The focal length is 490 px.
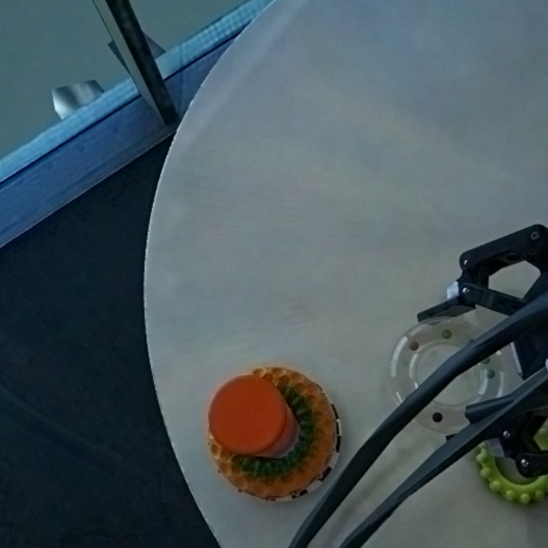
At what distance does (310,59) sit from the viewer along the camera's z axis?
56.8 centimetres

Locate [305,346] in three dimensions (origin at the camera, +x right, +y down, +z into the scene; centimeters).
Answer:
(2.9, 6.7, 44.9)

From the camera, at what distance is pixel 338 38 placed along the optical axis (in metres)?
0.575

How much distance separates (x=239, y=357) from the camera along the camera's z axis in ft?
1.481

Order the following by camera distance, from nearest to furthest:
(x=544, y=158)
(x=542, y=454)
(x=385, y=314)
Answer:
(x=542, y=454) < (x=385, y=314) < (x=544, y=158)

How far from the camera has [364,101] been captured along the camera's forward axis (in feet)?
1.776

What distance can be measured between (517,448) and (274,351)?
0.732ft

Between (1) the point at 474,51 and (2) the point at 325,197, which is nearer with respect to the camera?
(2) the point at 325,197

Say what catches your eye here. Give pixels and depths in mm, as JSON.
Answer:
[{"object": "dark green ring", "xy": [283, 466], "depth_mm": 309}]

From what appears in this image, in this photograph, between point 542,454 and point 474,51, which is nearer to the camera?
point 542,454

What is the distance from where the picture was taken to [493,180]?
0.493 m

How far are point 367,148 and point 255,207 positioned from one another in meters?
0.132

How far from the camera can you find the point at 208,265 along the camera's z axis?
1.602 feet

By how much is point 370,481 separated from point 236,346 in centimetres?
16.8

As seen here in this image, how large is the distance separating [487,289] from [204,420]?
0.859ft

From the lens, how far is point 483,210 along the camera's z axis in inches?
18.96

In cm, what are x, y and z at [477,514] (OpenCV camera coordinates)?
(16.7, 19.7, 38.2)

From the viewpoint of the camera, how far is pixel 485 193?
0.488m
